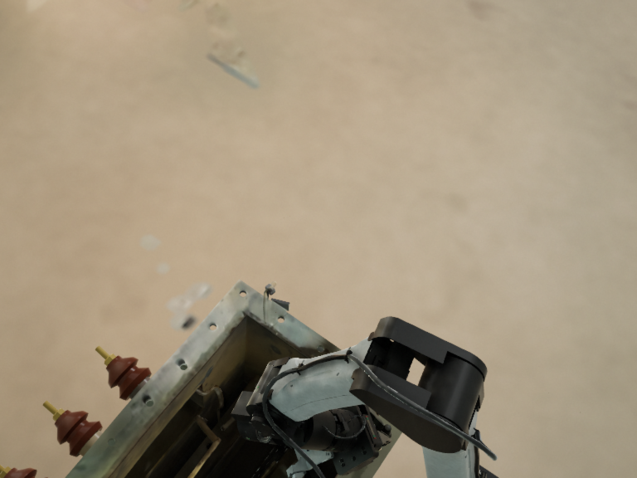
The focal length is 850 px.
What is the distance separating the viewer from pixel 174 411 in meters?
1.299

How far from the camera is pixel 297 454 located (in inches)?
47.49

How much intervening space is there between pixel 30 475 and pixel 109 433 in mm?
163

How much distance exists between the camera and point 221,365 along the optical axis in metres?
1.381

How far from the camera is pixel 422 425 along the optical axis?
0.847 meters

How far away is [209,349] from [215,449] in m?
0.188

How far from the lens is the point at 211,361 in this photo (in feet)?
4.321

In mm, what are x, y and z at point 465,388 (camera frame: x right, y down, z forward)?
(148, 151, 862)

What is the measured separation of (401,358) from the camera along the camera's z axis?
2.929ft

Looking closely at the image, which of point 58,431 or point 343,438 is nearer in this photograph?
point 343,438

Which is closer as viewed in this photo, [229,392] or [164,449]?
[164,449]

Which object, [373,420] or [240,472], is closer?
[373,420]

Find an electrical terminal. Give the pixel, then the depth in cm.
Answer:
[80, 431], 130.9 cm

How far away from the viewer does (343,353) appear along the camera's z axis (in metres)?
0.927

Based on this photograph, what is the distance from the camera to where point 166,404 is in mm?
1257

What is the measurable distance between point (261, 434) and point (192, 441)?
18.67 inches

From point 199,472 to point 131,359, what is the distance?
212 mm

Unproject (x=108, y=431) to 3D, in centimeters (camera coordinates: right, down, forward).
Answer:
(-30.5, 28.0, 122.5)

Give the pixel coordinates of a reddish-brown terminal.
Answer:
(128, 374)
